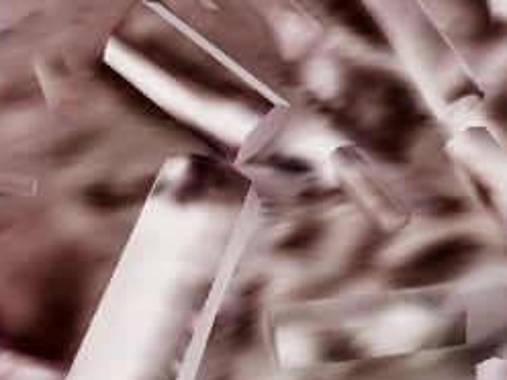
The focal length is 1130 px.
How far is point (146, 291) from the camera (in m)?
0.223
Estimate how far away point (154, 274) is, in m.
0.225
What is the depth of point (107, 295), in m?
0.227
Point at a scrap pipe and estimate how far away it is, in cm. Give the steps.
Pixel: (142, 307)
Opposite edges: (112, 275), (216, 314)
Span in the image = √((216 - 112)² + (314 - 275)²) = 111 px
True span ≈ 2.2 cm
Distance from the camera = focal length × true span / span in the image = 1130 × 2.2 / 111 = 22.4 cm
